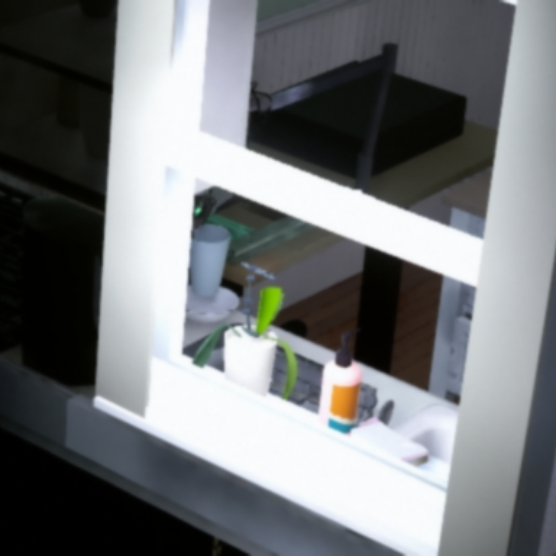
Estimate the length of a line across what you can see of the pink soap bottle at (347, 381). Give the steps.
Actual size ≈ 6.2 cm
Edges: (323, 378), (361, 383)
Size in the image = sqrt((361 - 323)^2 + (383 - 378)^2) = 38 px
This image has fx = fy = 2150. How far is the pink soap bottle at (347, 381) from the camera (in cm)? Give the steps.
Distance from the camera = focal length * actual size / size in the image = 2150 * 6.2 / 38 = 350.8 cm
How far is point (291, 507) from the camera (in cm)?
355.7
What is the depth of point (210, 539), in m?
3.75
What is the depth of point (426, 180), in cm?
522.5
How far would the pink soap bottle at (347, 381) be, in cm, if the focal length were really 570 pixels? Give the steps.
Distance from the camera = focal length * actual size / size in the image = 570 * 6.2 / 38 = 93.0 cm
